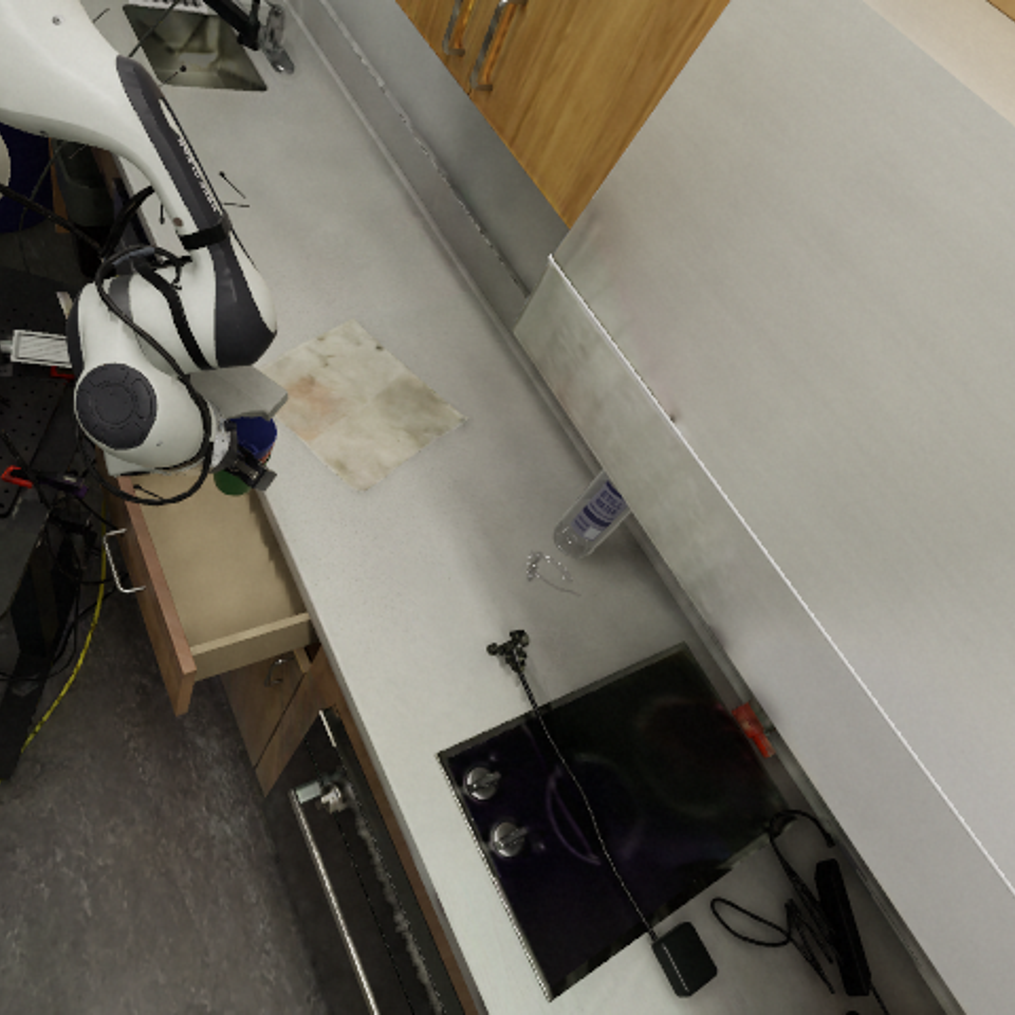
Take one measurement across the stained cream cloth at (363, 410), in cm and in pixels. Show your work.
True size ~ 28.7 cm
Endpoints: (297, 346), (411, 456)
Size in the image = sqrt((411 - 297)**2 + (456 - 346)**2) = 158 px
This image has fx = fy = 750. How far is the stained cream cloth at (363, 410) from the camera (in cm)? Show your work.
Distance = focal length * true size / size in the image = 750 * 28.7 / 158 = 136.2 cm
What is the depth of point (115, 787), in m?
1.645
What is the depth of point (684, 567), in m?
0.525
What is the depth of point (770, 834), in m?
1.081
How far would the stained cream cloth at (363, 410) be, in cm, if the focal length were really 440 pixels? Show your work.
Distance = focal length * true size / size in the image = 440 * 28.7 / 158 = 79.9 cm
